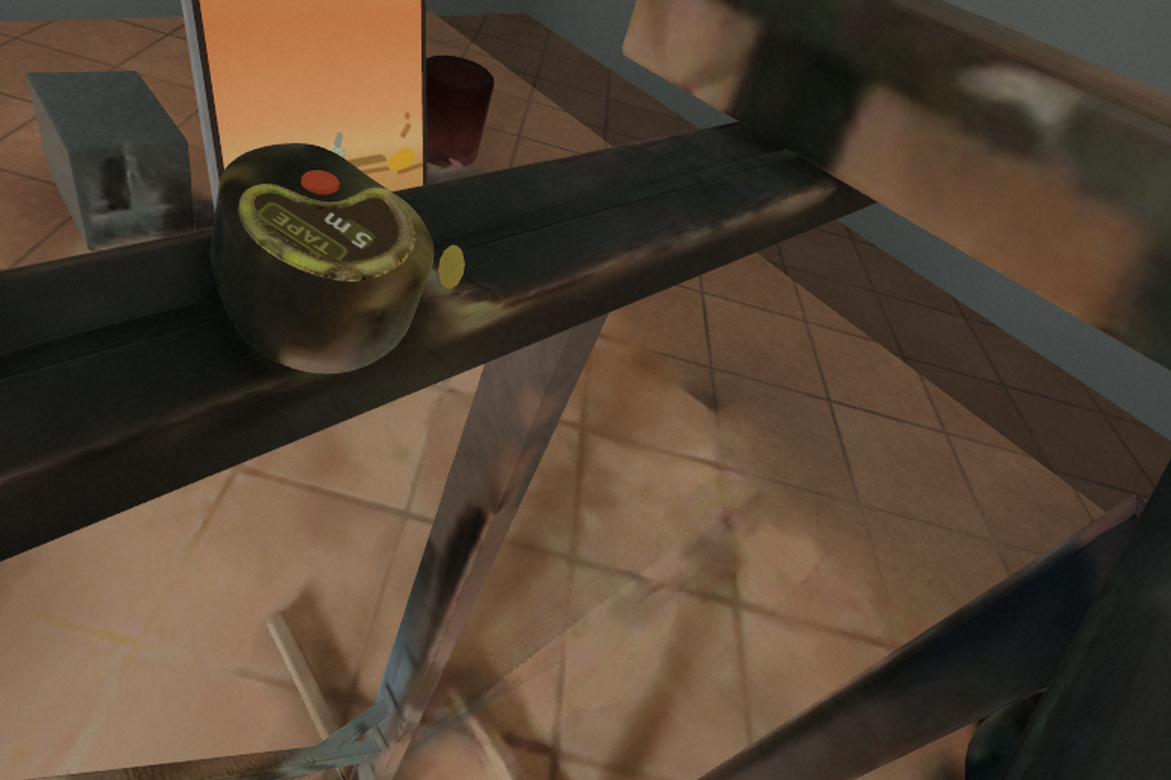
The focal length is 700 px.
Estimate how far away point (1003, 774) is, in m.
0.180
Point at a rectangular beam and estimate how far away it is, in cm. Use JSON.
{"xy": [939, 128], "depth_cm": 31.7}
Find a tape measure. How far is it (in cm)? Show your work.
Pixel: (366, 250)
Edges: (213, 222), (419, 299)
Size in pixels = √((419 - 213)² + (299 - 222)²) = 220 px
Real size ≈ 6.1 cm
Distance = focal length × real size / size in pixels = 700 × 6.1 / 220 = 19.4 cm
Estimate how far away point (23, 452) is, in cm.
15.5
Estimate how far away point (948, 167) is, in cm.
32.0
